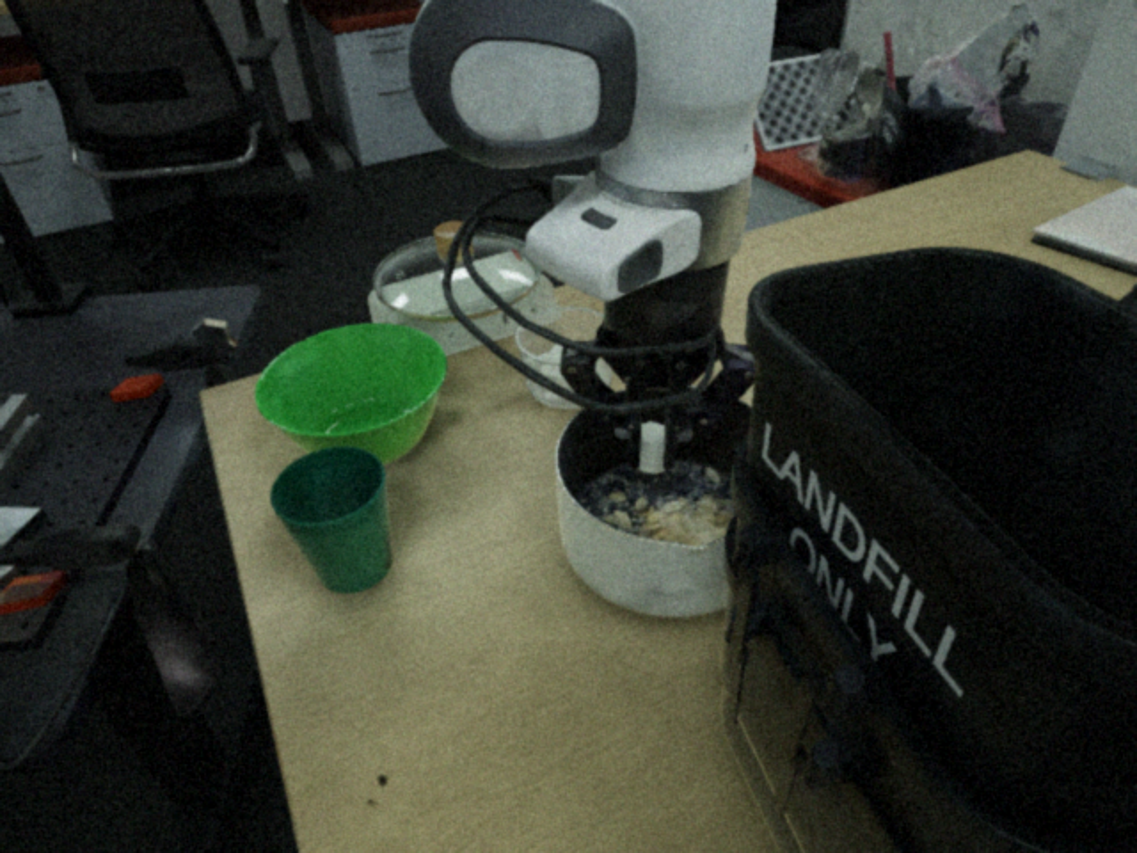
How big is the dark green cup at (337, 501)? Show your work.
Physical size ≈ 10.3 cm
Endpoints: (307, 454), (385, 576)
Apparent size = √((385 − 307)² + (576 − 454)²) = 145 px
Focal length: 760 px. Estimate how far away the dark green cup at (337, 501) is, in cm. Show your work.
Depth = focal length × physical size / apparent size = 760 × 10.3 / 145 = 54.0 cm
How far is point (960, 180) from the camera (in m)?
1.044
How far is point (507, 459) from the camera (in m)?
0.647
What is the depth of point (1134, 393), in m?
0.267
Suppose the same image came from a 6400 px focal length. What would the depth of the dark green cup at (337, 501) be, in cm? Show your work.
Depth = focal length × physical size / apparent size = 6400 × 10.3 / 145 = 454.6 cm
